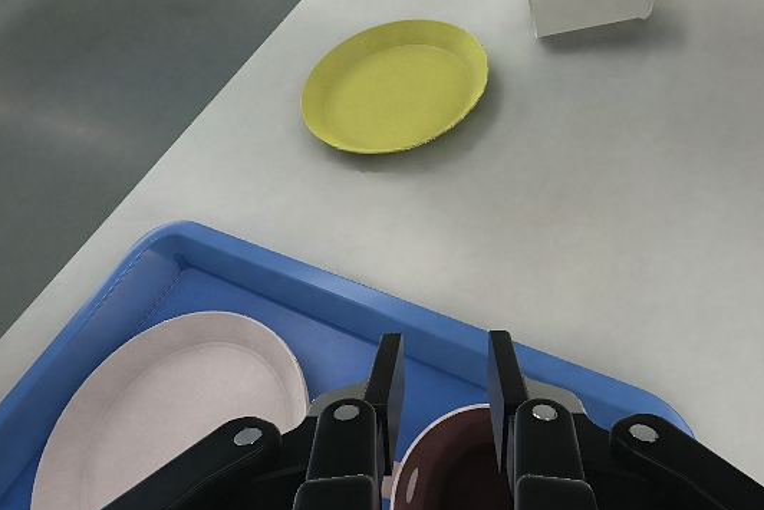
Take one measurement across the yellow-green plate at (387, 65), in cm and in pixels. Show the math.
Physical span ≈ 18.3 cm
Edges: (303, 117), (486, 56)
Span in pixels = sqrt((486 - 303)^2 + (117 - 56)^2) = 193 px
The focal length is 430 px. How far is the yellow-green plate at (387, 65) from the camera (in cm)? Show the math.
Distance = focal length * physical span / span in pixels = 430 * 18.3 / 193 = 40.8 cm
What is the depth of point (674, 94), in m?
0.375
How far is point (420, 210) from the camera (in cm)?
36.2
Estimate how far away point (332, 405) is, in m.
0.092
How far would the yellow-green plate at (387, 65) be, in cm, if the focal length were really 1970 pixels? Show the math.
Distance = focal length * physical span / span in pixels = 1970 * 18.3 / 193 = 186.8 cm
